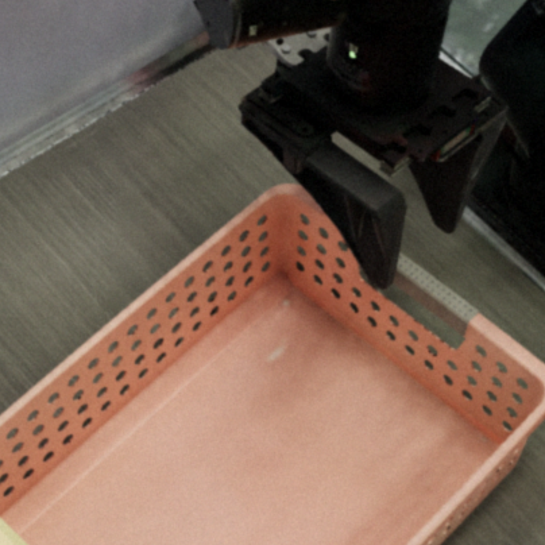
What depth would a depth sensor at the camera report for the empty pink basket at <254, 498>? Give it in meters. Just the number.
0.851
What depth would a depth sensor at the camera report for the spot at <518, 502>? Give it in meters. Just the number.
0.851
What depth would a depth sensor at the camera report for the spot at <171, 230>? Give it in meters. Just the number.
0.961
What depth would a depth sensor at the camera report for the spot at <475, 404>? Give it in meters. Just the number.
0.861
